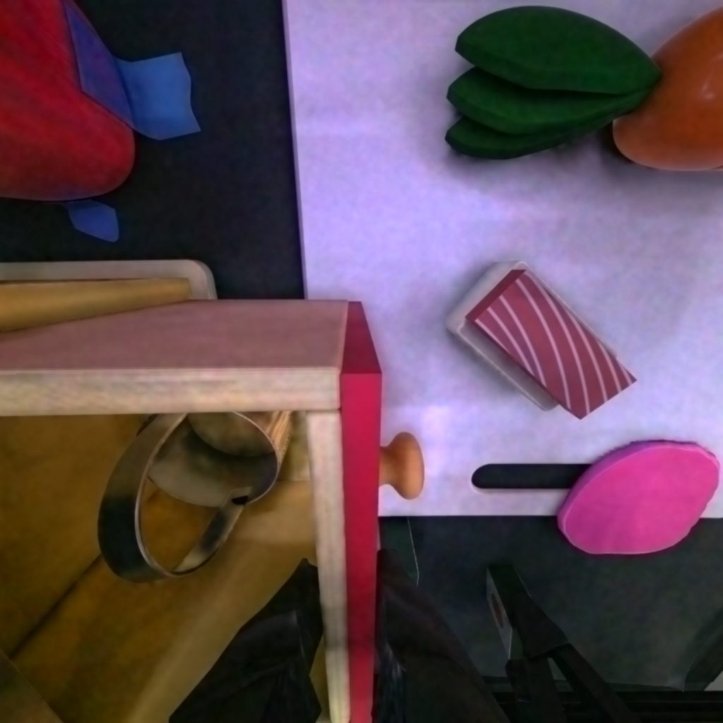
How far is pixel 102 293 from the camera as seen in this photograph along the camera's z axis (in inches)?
3.05

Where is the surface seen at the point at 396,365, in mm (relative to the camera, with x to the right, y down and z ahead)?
(19, 2, 134)

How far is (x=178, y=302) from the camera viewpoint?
106mm

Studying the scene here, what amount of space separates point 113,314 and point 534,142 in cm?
14.6

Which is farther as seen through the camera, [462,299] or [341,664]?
[462,299]

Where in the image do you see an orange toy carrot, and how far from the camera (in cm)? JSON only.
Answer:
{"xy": [580, 67], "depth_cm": 7.2}

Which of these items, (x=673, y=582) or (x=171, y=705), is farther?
(x=673, y=582)

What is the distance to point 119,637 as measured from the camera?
0.292 feet

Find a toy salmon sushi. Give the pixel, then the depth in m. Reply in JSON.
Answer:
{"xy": [519, 318], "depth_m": 0.093}

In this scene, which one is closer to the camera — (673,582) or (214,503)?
(214,503)

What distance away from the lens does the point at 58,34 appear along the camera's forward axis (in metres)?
0.07

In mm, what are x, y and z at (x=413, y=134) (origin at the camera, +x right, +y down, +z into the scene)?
(21, -91, 101)

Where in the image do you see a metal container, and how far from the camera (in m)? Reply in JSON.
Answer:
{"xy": [202, 471], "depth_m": 0.128}

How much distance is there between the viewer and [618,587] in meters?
0.20

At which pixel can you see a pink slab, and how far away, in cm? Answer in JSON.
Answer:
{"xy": [671, 474], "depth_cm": 15.1}

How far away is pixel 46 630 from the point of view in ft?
0.30

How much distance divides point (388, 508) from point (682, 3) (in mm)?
255

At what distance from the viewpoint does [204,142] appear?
106 mm

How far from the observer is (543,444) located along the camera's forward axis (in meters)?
0.15

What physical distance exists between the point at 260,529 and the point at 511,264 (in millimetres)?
166

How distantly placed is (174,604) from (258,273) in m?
0.14
